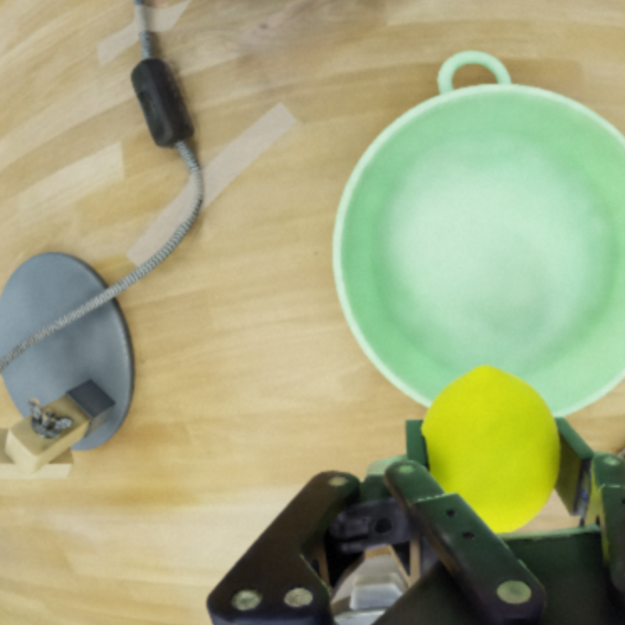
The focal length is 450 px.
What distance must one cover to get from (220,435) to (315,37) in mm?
250

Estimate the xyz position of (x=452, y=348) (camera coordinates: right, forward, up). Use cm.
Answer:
(7.6, 23.6, -1.9)

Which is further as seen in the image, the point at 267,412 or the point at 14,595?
the point at 14,595

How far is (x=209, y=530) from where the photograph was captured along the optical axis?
0.301m

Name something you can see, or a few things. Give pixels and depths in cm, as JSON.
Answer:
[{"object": "desk lamp", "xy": [49, 382], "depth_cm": 30.2}, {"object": "tape", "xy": [252, 145], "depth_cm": 24.7}, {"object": "green bowl", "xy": [575, 210], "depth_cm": 20.9}]

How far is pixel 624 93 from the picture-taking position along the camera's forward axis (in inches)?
7.60

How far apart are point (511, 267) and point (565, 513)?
16.7 centimetres

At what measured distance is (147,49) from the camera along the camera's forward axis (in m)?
0.241

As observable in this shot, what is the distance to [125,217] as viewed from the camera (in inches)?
10.76

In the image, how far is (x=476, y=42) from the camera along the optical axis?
21.0 centimetres

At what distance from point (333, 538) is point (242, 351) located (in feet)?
0.554

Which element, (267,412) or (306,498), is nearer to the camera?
(306,498)

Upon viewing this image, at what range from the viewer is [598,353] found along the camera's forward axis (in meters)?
0.190

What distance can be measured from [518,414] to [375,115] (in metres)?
0.178

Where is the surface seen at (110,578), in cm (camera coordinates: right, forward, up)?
(-20.5, 34.2, -23.2)

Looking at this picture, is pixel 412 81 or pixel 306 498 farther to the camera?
pixel 412 81

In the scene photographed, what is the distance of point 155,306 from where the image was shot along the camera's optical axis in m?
0.278

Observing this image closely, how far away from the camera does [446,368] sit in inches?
8.93
